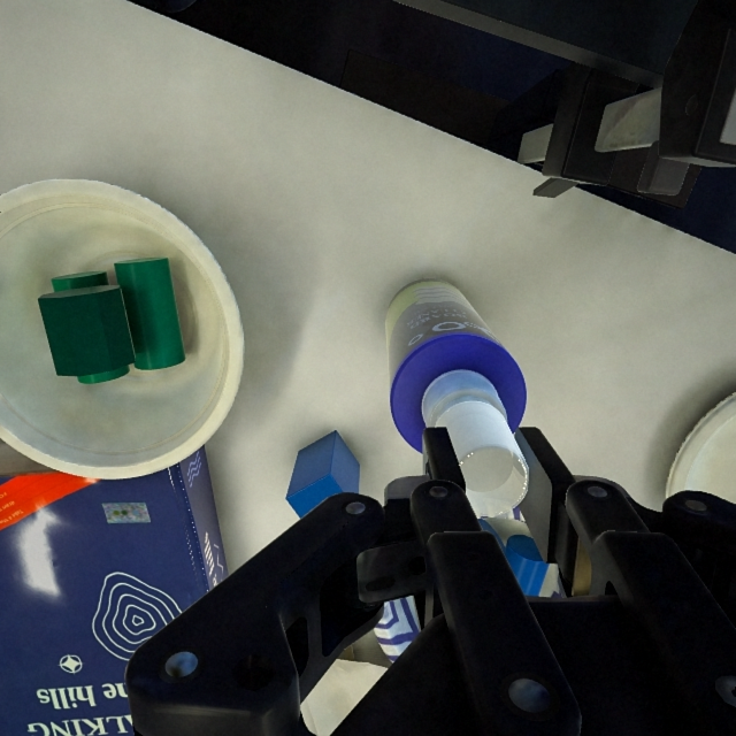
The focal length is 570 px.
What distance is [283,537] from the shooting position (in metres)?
0.11

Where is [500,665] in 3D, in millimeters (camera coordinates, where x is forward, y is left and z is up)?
(72, -17, -37)

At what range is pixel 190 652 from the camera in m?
0.08

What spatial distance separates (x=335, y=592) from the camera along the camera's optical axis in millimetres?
121

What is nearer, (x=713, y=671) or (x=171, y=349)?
(x=713, y=671)

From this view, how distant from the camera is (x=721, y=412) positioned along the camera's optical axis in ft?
1.11

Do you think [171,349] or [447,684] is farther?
[171,349]

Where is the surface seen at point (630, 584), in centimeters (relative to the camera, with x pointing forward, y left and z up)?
(8.8, -4.1, -3.4)

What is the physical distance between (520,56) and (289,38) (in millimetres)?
396

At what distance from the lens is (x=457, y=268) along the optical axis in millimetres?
334

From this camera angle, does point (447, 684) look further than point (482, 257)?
No

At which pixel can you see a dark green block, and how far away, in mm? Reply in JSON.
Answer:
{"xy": [93, 315], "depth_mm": 279}

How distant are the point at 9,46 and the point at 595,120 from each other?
30.0cm

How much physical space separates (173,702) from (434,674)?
3.5 cm

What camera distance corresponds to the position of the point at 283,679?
0.251 ft

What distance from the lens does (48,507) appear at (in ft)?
1.09

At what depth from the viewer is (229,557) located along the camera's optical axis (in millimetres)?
393

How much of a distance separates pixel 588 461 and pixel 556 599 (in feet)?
0.97
